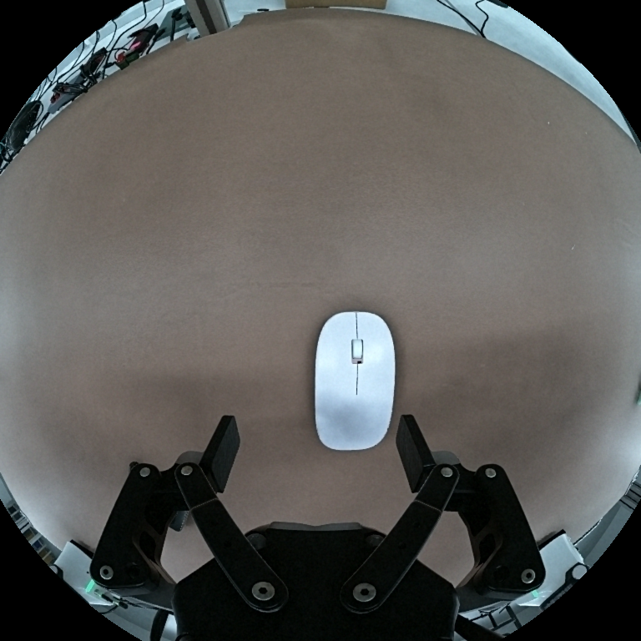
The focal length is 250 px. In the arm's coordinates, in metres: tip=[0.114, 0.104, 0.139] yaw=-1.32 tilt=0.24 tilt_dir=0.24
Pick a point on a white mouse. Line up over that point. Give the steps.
White mouse: pixel (345, 339)
Where the gripper would land: (318, 390)
Gap right in the picture ≈ 0.019 m
Gap up in the picture ≈ 0.037 m
Picture right, in the arm's axes = (cos(yaw), sin(yaw)) = (cos(-1.32), sin(-1.32)) = (0.248, -0.969)
Picture up, in the arm's axes = (-sin(yaw), cos(yaw)) = (0.969, 0.248)
Move = gap right × picture right + gap up × picture up = 0.019 × (0.248, -0.969) + 0.037 × (0.969, 0.248) = (0.041, -0.009) m
New position = tip + move = (0.114, 0.104) + (0.041, -0.009) = (0.155, 0.095) m
Distance to move = √(0.041² + (-0.009)²) = 0.042 m
Already lined up (within 0.02 m)? 0.042 ≥ 0.02, so no
